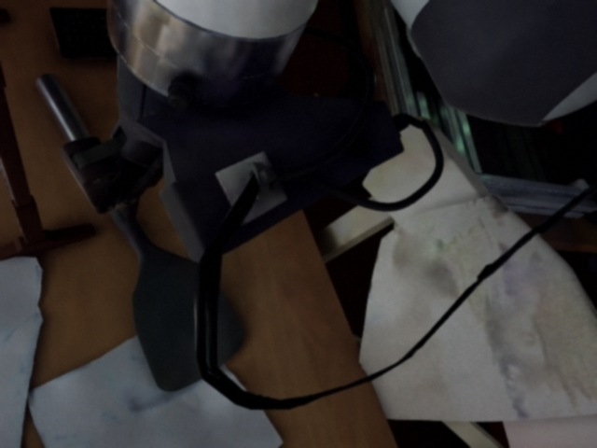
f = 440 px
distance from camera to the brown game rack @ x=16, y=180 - 29.8 centimeters
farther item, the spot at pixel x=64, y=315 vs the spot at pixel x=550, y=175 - the spot at pixel x=550, y=175
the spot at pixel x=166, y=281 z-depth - 40.0 centimeters
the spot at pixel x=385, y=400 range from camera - 47.1 centimeters
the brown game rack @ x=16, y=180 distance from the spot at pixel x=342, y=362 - 34.4 centimeters
